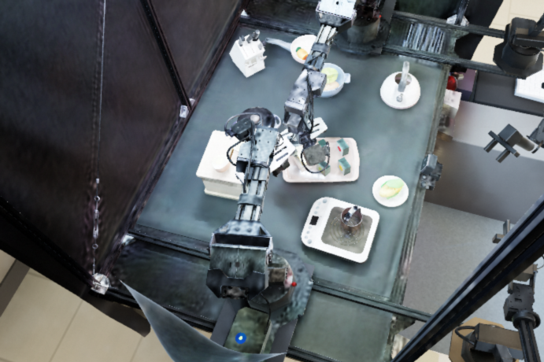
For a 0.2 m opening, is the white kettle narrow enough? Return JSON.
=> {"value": true}
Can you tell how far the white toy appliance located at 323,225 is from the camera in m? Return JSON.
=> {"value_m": 1.22}
